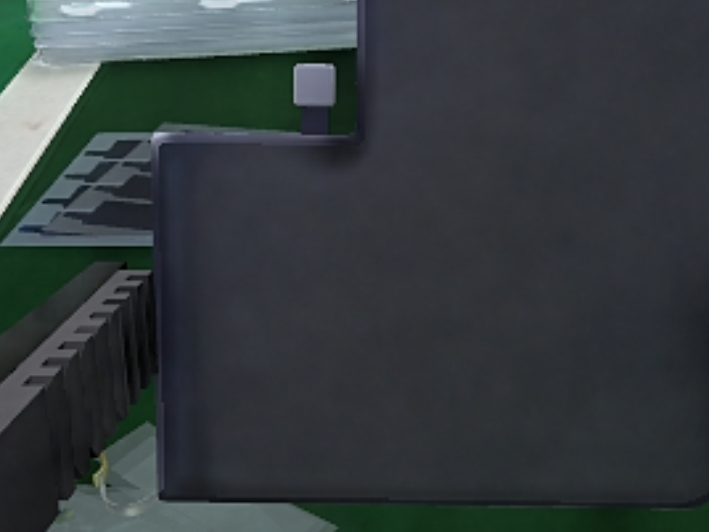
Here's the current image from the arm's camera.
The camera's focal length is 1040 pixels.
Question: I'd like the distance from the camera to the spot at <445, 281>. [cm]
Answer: 12

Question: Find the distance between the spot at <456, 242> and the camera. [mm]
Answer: 117

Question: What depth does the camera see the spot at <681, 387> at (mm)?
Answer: 116

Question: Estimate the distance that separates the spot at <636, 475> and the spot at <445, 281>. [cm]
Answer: 3

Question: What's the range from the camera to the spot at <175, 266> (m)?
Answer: 0.12

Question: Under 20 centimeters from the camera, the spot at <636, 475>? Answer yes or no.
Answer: Yes

